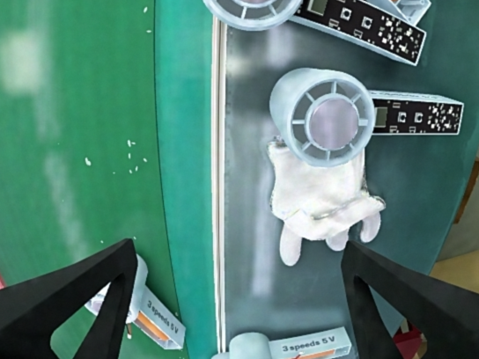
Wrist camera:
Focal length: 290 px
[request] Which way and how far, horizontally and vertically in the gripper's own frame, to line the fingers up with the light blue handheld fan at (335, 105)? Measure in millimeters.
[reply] 52 mm to the right / 46 mm up
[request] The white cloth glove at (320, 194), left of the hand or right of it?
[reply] right
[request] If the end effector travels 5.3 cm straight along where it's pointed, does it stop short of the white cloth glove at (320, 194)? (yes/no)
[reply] yes
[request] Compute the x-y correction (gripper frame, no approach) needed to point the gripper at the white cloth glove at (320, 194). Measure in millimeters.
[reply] 63 mm to the right / 38 mm down
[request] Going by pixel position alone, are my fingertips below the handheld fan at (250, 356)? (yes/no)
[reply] no
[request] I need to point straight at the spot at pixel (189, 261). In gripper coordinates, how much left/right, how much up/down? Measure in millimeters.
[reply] 52 mm to the left / 125 mm down
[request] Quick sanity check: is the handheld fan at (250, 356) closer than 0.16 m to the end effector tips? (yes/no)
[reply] no
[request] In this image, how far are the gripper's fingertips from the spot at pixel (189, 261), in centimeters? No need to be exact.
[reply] 19 cm
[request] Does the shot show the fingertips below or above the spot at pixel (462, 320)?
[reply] above
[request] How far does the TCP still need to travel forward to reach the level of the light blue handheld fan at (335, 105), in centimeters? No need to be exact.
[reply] 6 cm
